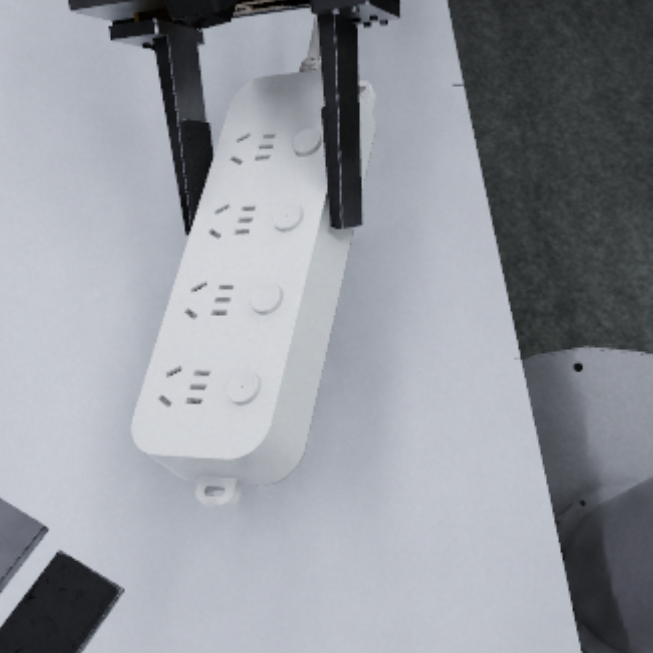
Compute the norm of the vector from the point at [294, 370] to the white power strip near [288, 254].
Answer:
5.4 cm
Say the depth of the white power strip near [288, 254].
Answer:
36.4 cm
distance from camera to the point at [443, 320]?
Answer:
47.6 cm
How far does the point at [463, 591] lie from the point of view of this shot?
Answer:
41.1 cm
